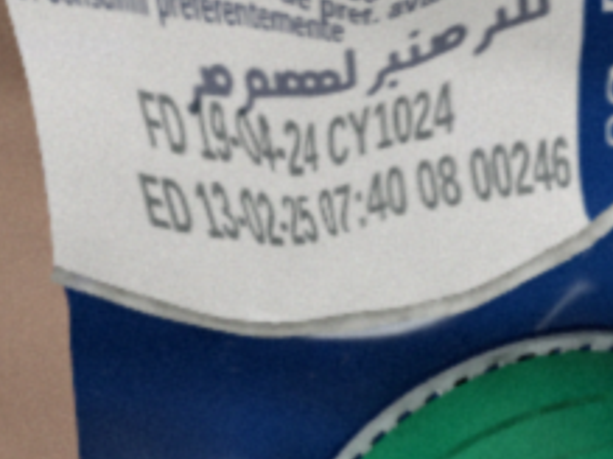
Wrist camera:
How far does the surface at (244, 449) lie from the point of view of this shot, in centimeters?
Roughly 8.4 cm
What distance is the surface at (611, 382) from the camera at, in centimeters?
Roughly 8.0 cm
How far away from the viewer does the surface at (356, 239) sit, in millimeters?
Roughly 77 mm
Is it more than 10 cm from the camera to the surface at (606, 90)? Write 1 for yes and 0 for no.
0
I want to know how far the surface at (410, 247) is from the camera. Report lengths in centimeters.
Roughly 7.8 cm
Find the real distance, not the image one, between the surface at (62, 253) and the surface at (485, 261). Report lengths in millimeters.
Roughly 25 mm
